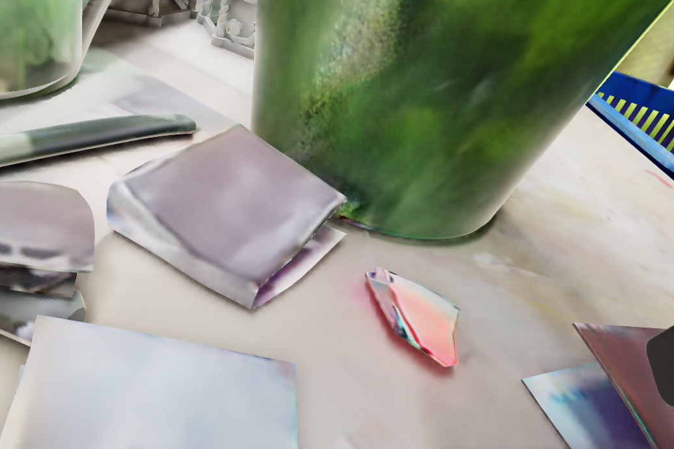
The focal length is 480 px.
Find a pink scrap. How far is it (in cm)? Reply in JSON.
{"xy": [423, 311], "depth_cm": 13.6}
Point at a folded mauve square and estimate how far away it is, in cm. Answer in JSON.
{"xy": [215, 189], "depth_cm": 13.5}
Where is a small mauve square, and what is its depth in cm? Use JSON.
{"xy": [44, 251], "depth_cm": 9.9}
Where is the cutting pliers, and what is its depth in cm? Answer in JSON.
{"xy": [104, 132], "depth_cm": 16.5}
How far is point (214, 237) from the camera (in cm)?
12.5
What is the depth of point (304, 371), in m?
0.112
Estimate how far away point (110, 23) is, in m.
0.283
